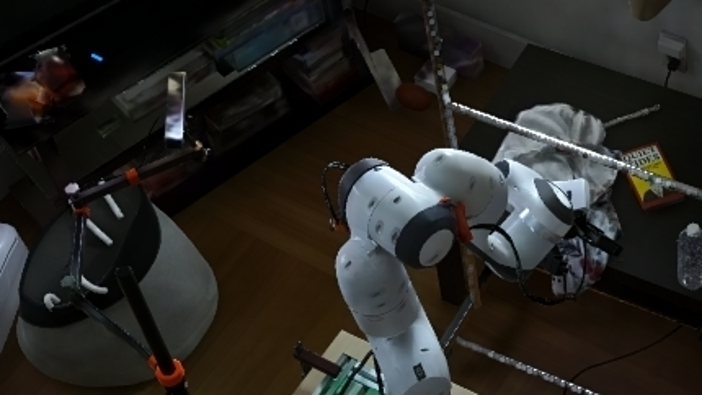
**I'm trying to figure out if the spot at (213,5) or the clothes rack @ (433,33) is closer to the camera. Which?
Options: the clothes rack @ (433,33) | the spot at (213,5)**
the clothes rack @ (433,33)

**please estimate depth for the water bottle @ (691,258)
Options: 325 cm | 183 cm**
325 cm

**The spot at (214,154) is it farther from camera than the spot at (595,198)?
Options: No | Yes**
Yes

**I'd like the distance from the camera to the spot at (178,103).
Options: 145 cm | 280 cm**
280 cm

